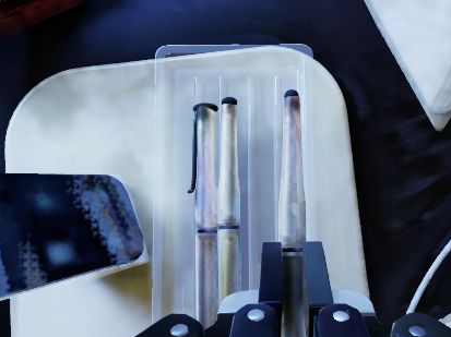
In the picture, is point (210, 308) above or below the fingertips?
below
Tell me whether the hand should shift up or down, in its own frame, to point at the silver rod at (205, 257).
down
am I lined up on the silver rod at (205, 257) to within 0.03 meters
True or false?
false
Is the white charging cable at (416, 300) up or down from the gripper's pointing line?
down
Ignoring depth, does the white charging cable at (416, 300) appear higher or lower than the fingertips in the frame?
lower
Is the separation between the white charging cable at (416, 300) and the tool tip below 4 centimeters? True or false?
false
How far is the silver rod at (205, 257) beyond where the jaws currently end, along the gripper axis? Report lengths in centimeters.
2.7 centimeters
